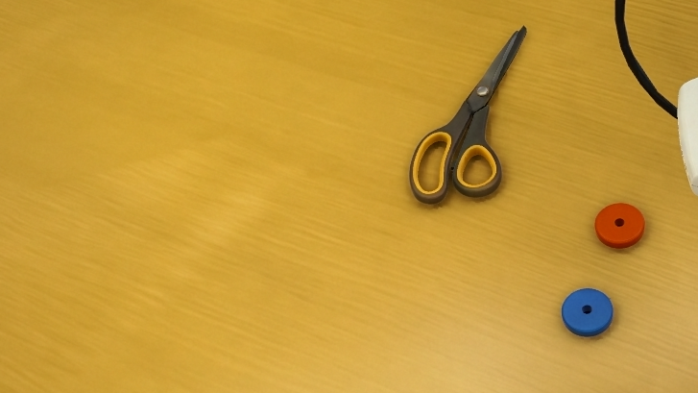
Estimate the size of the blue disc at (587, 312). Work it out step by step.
True size ≈ 3.8 cm
Endpoints: (561, 312), (613, 312)
Size in the image = 613 - 561 = 52 px
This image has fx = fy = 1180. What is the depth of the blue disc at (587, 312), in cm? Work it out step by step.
Depth = focal length * true size / size in the image = 1180 * 3.8 / 52 = 86.2 cm
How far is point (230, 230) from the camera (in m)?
1.00
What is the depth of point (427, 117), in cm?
101.8
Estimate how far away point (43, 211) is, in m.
1.05
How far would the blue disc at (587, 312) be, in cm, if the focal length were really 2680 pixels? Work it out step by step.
Depth = focal length * true size / size in the image = 2680 * 3.8 / 52 = 195.8 cm
